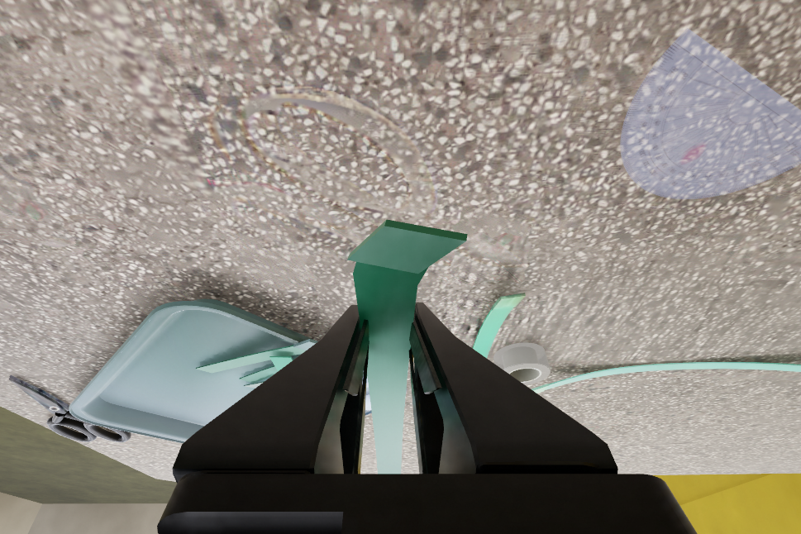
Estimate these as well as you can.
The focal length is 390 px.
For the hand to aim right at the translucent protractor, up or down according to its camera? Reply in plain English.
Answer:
To be aimed dead at the translucent protractor, I should move in my camera view up.
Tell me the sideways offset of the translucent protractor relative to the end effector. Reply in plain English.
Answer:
To line the gripper up with the translucent protractor, it needs to move 141mm to the right.
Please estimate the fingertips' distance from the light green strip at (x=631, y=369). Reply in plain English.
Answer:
Distance from the claw tips to the light green strip at (x=631, y=369) is estimated at 304mm.
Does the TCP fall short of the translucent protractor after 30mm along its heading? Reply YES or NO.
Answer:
YES
